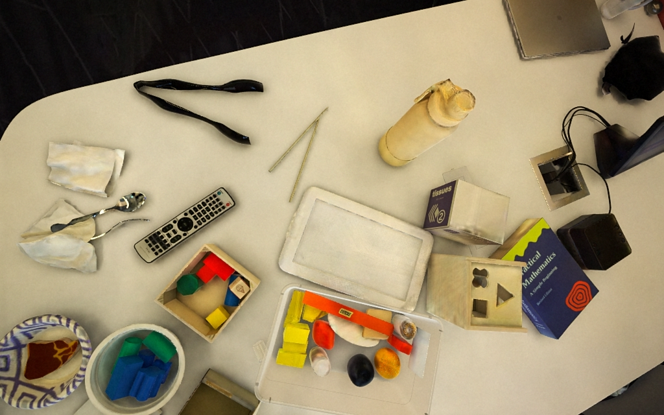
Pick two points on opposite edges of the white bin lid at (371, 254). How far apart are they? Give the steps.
Actual span: about 34.3 cm
Edge pixels: (289, 225), (424, 274)
Span in pixels = sqrt((424 - 289)^2 + (274 - 225)^2) = 144 px
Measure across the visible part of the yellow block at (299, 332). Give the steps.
Actual span: about 5.1 cm
Edge pixels: (284, 330), (308, 334)
Span in pixels = sqrt((308 - 284)^2 + (334 - 330)^2) = 24 px
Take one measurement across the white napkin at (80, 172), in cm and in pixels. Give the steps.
Actual span: about 9.9 cm
Edge pixels: (77, 191), (87, 144)
Span in pixels = sqrt((87 - 77)^2 + (191 - 144)^2) = 48 px
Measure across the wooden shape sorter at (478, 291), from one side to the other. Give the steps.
Actual span: about 14.0 cm
Edge pixels: (476, 331), (480, 257)
Span in pixels = sqrt((480 - 476)^2 + (331 - 257)^2) = 74 px
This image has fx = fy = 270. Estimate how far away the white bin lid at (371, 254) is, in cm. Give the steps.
Distance from the camera = focal length * actual span / span in pixels = 270 * 34.3 / 144 = 64.3 cm
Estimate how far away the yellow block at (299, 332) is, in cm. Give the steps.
Distance from the camera = focal length * actual span / span in pixels = 270 * 5.1 / 24 = 57.4 cm
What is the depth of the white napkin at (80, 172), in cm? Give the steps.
Distance from the camera = focal length * actual span / span in pixels = 270 * 9.9 / 48 = 55.7 cm
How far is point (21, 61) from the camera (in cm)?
121.9
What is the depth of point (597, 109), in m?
0.837
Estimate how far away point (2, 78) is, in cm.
119.6
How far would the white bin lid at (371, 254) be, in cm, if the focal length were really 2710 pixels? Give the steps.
Distance from the camera = focal length * actual span / span in pixels = 2710 * 34.3 / 144 = 645.5 cm
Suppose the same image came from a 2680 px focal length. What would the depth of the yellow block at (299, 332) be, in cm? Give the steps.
Distance from the camera = focal length * actual span / span in pixels = 2680 * 5.1 / 24 = 569.5 cm
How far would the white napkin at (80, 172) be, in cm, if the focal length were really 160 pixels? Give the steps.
Distance from the camera = focal length * actual span / span in pixels = 160 * 9.9 / 48 = 33.0 cm
